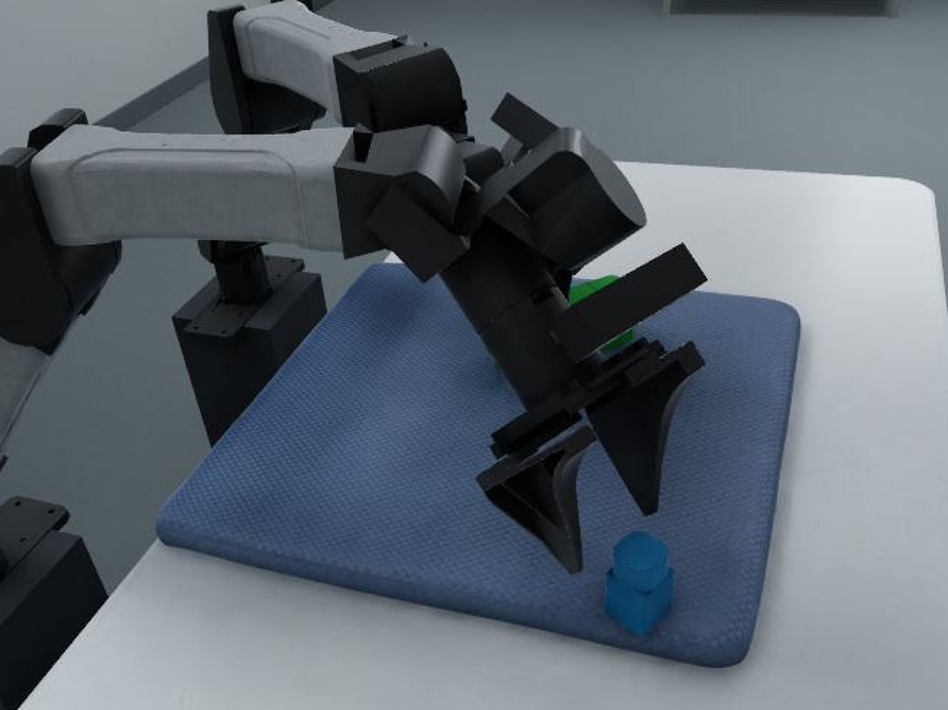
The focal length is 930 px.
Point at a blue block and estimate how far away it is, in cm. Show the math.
Pixel: (633, 597)
Endpoints: (636, 633), (643, 532)
Span in the image = sqrt((643 - 636)**2 + (633 - 532)**2) = 101 px
True span ~ 6.7 cm
Distance from the camera = focal length * true span / span in the image = 930 * 6.7 / 101 = 61.7 cm
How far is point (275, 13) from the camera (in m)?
0.78
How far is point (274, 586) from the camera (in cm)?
69.3
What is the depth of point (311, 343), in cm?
91.4
